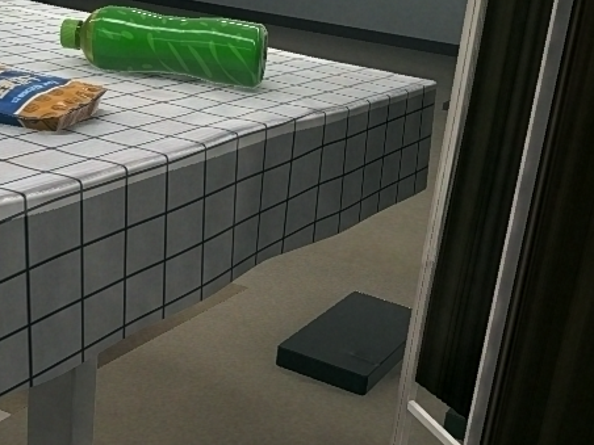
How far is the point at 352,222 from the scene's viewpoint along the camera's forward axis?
3.214 feet

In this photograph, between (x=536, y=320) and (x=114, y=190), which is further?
(x=114, y=190)

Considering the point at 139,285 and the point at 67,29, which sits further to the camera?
the point at 67,29

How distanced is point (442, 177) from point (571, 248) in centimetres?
93.9

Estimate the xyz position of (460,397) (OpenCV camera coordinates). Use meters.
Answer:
(0.242, 0.259, 1.419)

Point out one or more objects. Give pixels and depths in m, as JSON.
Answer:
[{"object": "green drink bottle", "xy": [167, 37], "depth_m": 0.927}]

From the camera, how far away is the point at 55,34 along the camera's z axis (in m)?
1.127

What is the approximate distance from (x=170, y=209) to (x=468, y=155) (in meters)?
0.768

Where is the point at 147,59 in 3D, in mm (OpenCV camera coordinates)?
(-149, -163, 936)

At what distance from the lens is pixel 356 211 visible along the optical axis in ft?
3.225

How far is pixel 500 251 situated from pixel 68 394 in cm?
61.5

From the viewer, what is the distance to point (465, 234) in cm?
139.2

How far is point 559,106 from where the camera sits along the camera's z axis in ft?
1.658

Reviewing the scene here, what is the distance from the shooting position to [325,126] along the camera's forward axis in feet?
2.890

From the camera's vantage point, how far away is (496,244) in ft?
4.361

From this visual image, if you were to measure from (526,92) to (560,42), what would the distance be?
779 mm

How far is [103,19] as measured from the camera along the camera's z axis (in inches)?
36.75

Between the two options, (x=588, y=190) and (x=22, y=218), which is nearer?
(x=588, y=190)
